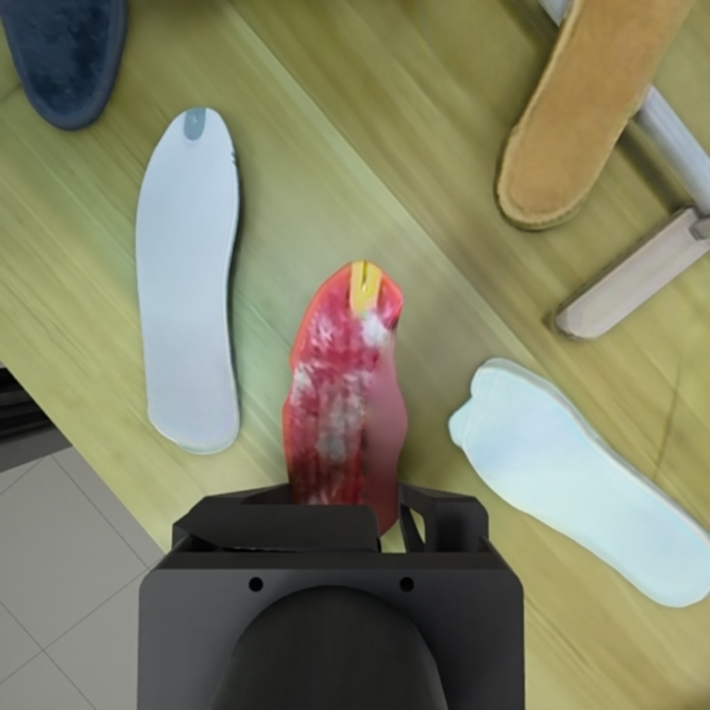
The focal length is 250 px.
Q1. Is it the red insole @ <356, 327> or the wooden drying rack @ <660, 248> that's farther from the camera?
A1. the wooden drying rack

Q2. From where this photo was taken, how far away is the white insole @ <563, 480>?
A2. roughly 17.7 cm

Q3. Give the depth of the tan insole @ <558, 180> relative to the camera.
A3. roughly 15.6 cm

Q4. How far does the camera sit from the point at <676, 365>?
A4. roughly 17.3 cm

